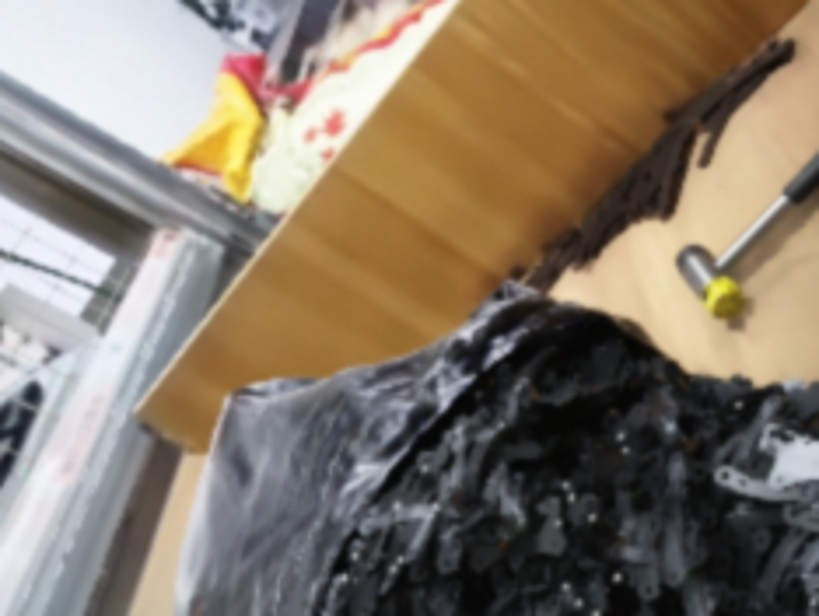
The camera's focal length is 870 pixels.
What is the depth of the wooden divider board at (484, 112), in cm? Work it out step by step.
Physical span: about 20.5 cm
Edge pixels: (418, 45), (587, 215)
Span in the image = sqrt((587 - 418)^2 + (215 - 45)^2) = 240 px
Depth = focal length * physical span / span in the image = 870 * 20.5 / 240 = 74.3 cm
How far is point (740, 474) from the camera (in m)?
0.381
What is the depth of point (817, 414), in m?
0.419
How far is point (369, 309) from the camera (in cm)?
81.4
